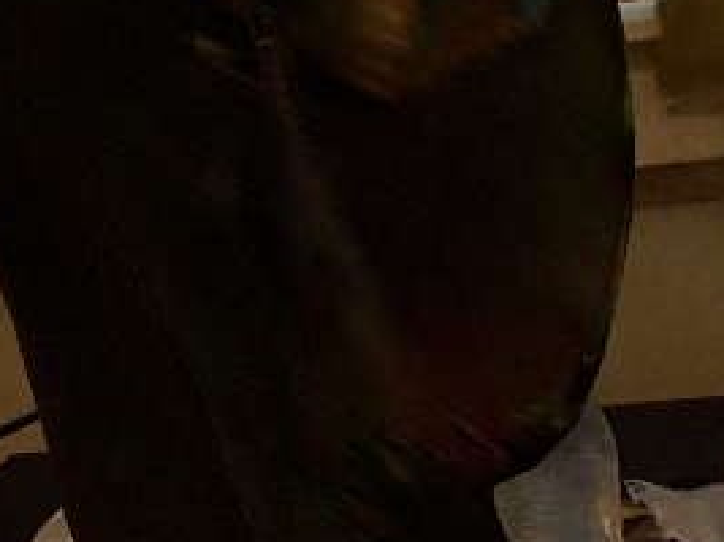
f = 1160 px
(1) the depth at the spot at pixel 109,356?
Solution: ~22.6 cm.
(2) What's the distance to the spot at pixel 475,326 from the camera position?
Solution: ~22.4 cm.
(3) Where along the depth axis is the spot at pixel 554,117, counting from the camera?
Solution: ~23.1 cm.
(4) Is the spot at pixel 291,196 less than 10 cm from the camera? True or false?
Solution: False.
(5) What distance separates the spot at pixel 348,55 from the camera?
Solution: ~23.4 cm.
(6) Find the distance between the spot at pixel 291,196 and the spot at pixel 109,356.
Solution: ~4.7 cm.
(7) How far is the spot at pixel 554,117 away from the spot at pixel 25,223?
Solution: ~10.6 cm.
